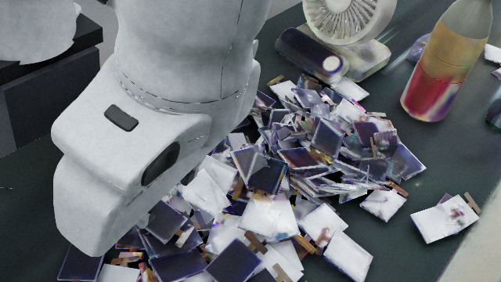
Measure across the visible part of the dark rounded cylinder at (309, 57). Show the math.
Real span ~ 4.5 cm
Endpoints: (303, 68), (320, 42)
Span in pixels = sqrt((320 - 303)**2 + (68 - 42)**2) = 31 px
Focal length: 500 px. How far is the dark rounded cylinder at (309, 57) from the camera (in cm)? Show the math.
Distance from the camera = focal length * real span / span in pixels = 500 * 4.5 / 31 = 72.6 cm
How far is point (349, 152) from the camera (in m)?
0.59
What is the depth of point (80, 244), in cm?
33.6
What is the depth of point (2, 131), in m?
0.67
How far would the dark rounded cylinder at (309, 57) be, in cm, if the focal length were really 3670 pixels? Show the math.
Distance from the camera = focal length * real span / span in pixels = 3670 * 4.5 / 31 = 532.7 cm
